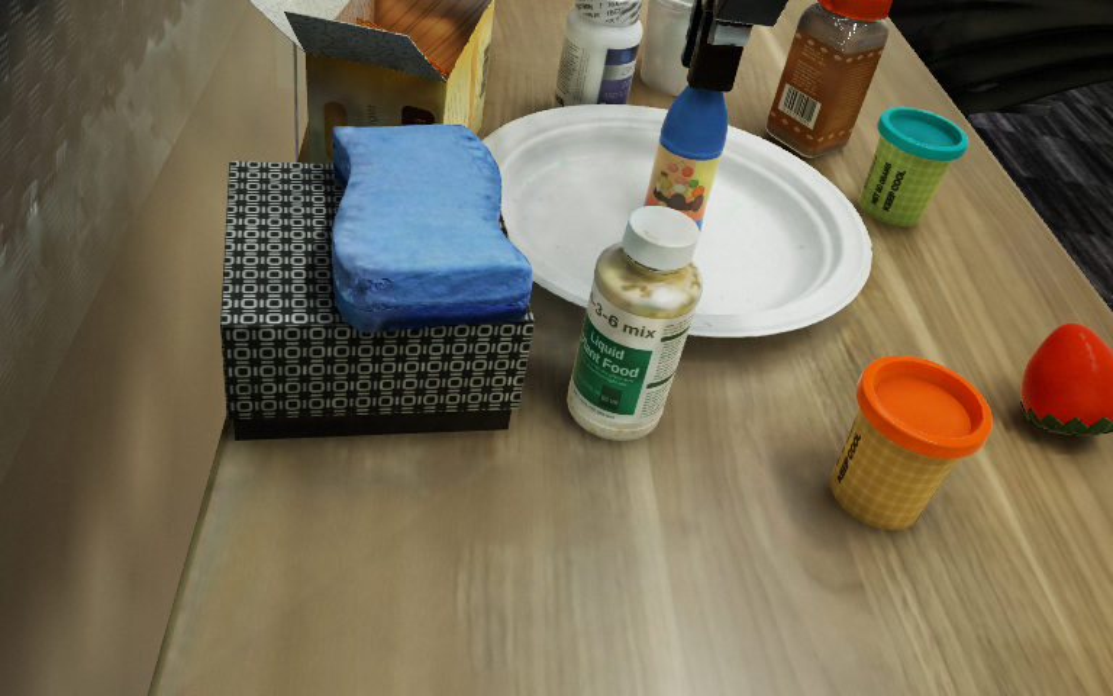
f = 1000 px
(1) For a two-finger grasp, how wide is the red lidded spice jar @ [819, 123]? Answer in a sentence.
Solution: The red lidded spice jar @ [819, 123] is approximately 5.5 centimeters in width.
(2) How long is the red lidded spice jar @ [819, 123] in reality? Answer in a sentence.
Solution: The longest visible dimension of the red lidded spice jar @ [819, 123] is 8.7 centimeters.
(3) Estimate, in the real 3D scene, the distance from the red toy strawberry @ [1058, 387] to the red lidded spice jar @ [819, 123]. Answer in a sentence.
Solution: The real-world distance between the red toy strawberry @ [1058, 387] and the red lidded spice jar @ [819, 123] is approximately 24.4 centimeters.
